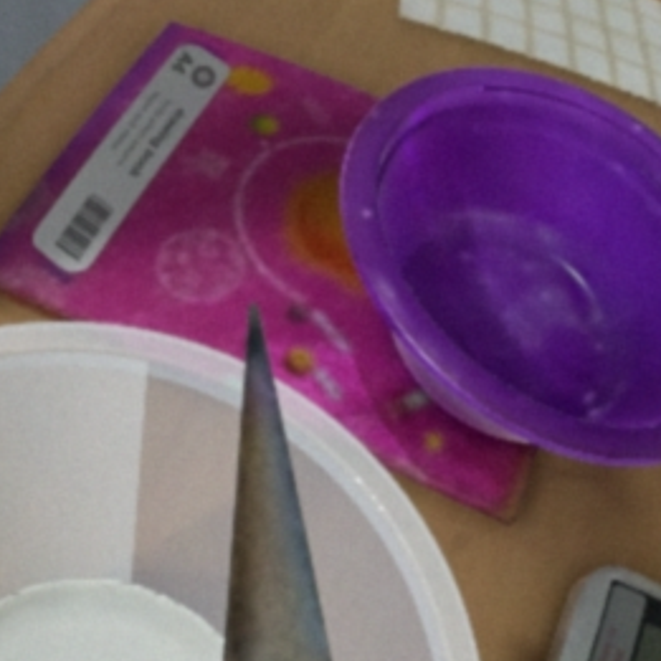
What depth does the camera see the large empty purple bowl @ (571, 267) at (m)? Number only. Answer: 0.344
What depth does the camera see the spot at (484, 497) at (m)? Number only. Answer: 0.285
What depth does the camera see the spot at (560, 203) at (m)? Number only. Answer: 0.336
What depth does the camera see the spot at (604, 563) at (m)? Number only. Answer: 0.292
